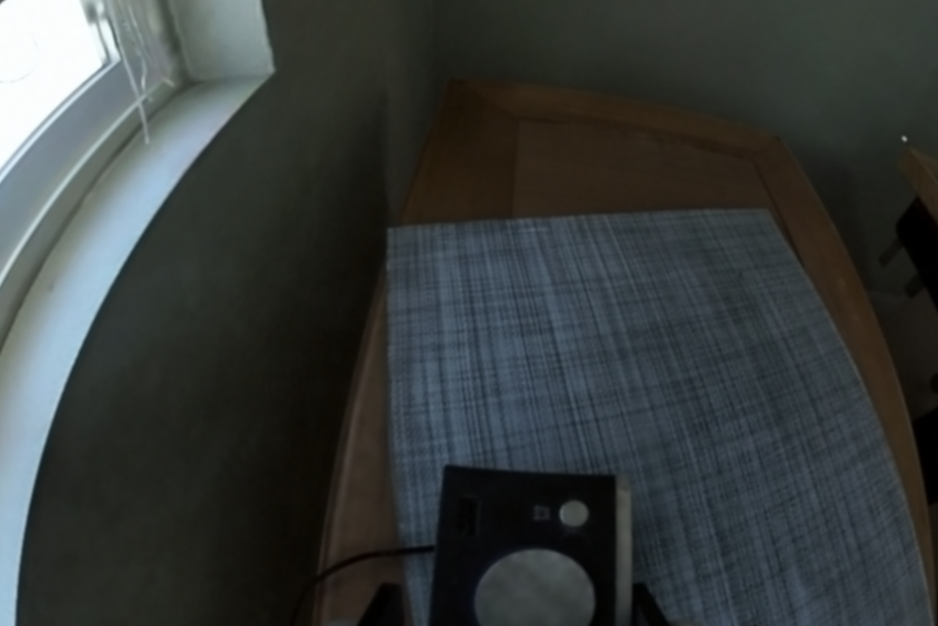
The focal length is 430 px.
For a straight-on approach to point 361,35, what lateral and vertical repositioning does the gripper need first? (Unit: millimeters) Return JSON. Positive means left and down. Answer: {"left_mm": 144, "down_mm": -385}
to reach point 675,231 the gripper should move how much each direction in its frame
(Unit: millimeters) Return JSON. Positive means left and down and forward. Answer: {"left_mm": -126, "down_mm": -188, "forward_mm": 148}
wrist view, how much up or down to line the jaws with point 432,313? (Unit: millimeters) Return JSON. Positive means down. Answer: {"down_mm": -121}
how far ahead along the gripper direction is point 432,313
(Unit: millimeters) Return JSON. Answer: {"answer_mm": 92}
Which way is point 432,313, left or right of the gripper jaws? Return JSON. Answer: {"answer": "left"}
